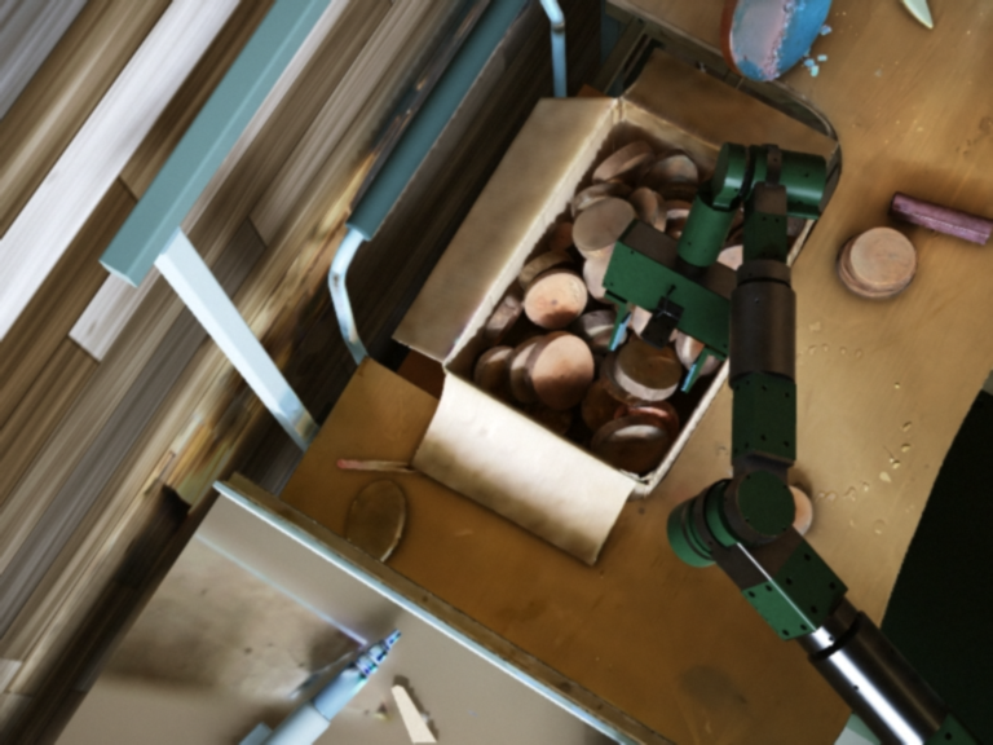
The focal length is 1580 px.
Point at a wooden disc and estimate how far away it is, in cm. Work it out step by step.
Pixel: (649, 365)
Edge pixels: (616, 357), (678, 381)
Apparent size = sqrt((678 - 616)**2 + (381 - 357)**2) = 66 px
Actual size ~ 7.2 cm
Distance from the camera = focal length * actual size / apparent size = 1580 * 7.2 / 66 = 172.4 cm
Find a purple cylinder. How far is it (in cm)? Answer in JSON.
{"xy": [979, 229], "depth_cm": 177.2}
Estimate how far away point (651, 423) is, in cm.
171.8
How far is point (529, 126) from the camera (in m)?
1.856
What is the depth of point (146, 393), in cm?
155.7
